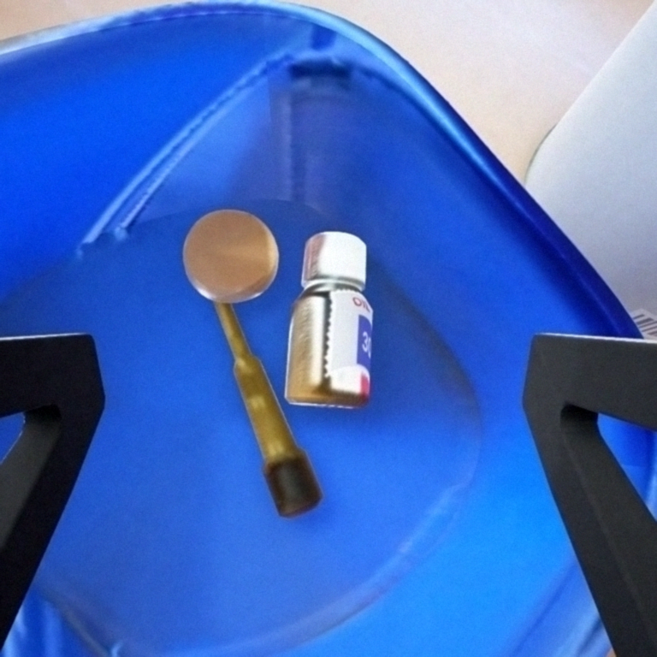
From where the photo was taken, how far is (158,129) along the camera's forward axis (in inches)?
7.23

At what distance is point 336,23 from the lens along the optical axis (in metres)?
0.146

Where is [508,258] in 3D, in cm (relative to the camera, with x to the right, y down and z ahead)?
(5.3, -2.0, 15.2)

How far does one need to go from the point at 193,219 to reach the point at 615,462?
205 millimetres

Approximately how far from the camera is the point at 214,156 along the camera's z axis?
8.05 inches

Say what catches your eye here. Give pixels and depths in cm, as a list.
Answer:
- yellow screwdriver (285,490): 20.2 cm
- small bottle (334,342): 19.7 cm

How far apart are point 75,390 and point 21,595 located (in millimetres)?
29

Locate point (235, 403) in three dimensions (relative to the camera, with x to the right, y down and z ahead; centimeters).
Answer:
(-4.0, 3.3, 22.5)

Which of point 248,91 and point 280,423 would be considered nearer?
point 248,91

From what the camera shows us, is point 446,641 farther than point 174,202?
No

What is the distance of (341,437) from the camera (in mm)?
223

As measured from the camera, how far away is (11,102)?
15.5 centimetres

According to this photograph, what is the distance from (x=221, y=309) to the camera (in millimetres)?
226

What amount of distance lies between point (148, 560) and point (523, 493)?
0.150 metres

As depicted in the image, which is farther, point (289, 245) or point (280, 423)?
point (289, 245)

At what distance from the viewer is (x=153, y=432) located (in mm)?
222

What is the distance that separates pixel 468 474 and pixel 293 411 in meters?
0.078

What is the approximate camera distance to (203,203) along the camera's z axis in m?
0.233
